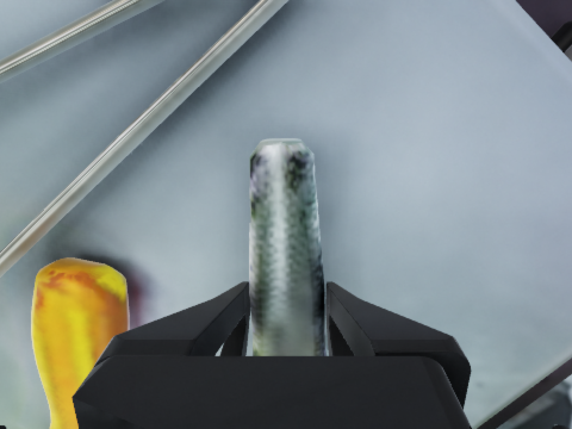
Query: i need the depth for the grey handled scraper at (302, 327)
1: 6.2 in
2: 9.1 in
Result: 1
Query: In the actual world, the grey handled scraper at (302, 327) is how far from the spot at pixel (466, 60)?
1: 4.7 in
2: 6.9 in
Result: 1
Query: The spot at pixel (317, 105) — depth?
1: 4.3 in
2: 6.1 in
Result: 2
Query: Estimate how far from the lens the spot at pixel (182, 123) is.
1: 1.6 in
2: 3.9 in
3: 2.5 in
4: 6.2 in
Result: 4
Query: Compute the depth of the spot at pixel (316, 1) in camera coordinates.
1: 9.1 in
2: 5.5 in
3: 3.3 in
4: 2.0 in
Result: 2
